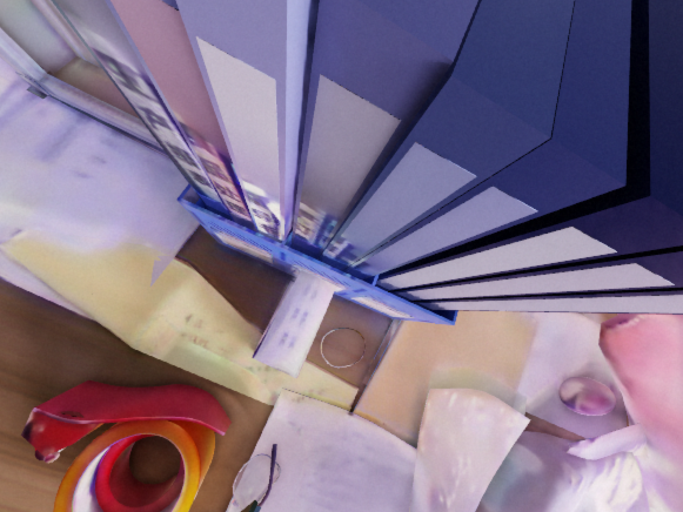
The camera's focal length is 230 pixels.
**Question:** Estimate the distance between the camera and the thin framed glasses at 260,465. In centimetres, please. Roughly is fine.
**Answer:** The depth at the thin framed glasses at 260,465 is 28 cm.

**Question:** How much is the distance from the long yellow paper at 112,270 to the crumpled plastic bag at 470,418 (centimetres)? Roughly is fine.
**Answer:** Measured in 3D, the distance from the long yellow paper at 112,270 to the crumpled plastic bag at 470,418 is 52 cm.

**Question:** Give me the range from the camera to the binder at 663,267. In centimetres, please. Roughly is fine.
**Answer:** Along the camera's viewing axis, the binder at 663,267 is 8 cm out.

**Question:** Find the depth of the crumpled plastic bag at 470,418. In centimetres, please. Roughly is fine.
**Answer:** The distance from the camera to the crumpled plastic bag at 470,418 comes out to 33 cm.

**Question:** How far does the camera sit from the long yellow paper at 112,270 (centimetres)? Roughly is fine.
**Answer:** In camera coordinates, the long yellow paper at 112,270 has a depth of 29 cm.

